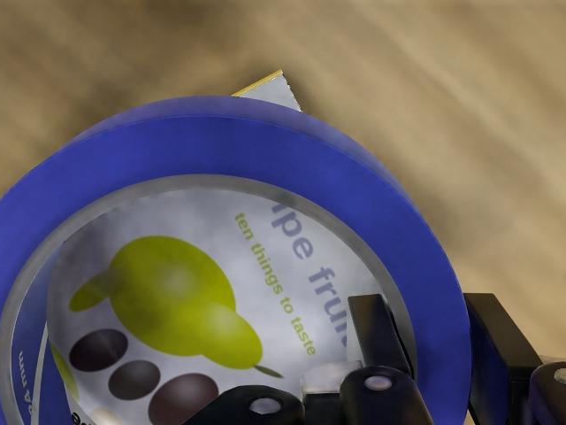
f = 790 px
- Along the viewing direction, how far away is the spot at pixel (472, 71) in cm?
- 19.3 centimeters.
- Estimate depth: the spot at pixel (369, 83). (in cm)
- 19.4 centimeters.
- Quick one: the spot at pixel (217, 34) or the blue tape roll at pixel (210, 135), which is farther out from the camera?
- The spot at pixel (217, 34).
- From the camera's point of view, is the spot at pixel (335, 215) more than 6 centimeters away?
- Yes.
- The spot at pixel (431, 149) — depth in cm?
- 19.8 centimeters.
- Has the spot at pixel (118, 11) got more than 50 centimeters of space between it and the camera?
- No.
- please estimate depth for the spot at pixel (269, 43)
(in cm)
- 19.1 centimeters.
